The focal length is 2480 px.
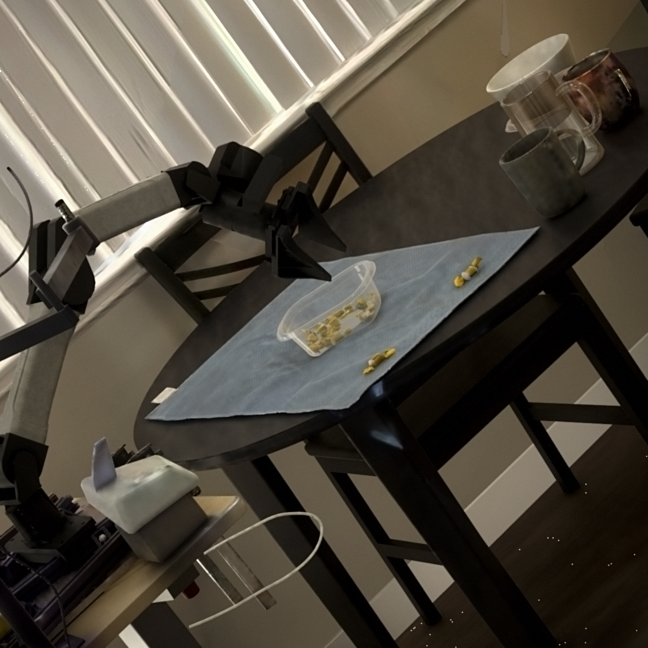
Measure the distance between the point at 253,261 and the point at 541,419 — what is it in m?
0.614

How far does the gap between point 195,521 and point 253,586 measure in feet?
1.364

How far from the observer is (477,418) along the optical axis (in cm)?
414.3

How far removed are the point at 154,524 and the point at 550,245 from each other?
702 mm

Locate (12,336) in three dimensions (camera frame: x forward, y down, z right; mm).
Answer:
(2719, 14, -341)

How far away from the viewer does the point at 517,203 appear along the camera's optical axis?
146.84 inches

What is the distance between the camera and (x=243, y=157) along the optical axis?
3640 mm

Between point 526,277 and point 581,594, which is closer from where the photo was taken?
point 526,277

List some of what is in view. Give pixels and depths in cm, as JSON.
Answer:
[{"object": "clear plastic container", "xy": [360, 307], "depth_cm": 362.9}, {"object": "gray mug", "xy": [537, 180], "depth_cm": 352.2}]

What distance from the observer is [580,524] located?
14.931 feet

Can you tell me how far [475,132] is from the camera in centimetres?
424.1

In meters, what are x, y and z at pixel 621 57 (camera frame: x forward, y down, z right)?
(4.078, -0.438, 0.489)

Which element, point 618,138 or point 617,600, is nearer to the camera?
point 618,138

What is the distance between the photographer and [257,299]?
4.181 m

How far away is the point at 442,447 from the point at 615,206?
0.792 meters

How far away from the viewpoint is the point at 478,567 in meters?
3.557

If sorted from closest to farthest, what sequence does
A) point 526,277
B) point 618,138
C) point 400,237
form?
point 526,277, point 618,138, point 400,237

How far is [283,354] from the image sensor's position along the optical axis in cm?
378.7
